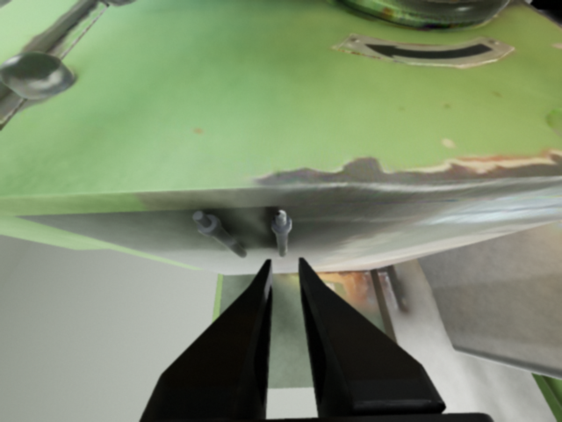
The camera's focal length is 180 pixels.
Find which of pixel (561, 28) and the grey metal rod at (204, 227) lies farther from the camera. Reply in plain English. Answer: Farther: pixel (561, 28)
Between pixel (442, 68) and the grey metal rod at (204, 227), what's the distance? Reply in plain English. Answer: Approximately 0.123m.
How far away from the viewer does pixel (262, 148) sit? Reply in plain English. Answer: I'd estimate 0.061m.
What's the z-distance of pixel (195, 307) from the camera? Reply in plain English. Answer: About 1.686m from the camera.
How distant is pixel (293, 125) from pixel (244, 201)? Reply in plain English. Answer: It's about 0.033m.
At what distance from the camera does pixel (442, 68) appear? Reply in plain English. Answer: Roughly 0.078m from the viewpoint.
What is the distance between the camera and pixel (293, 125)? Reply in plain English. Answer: 0.065m or so.
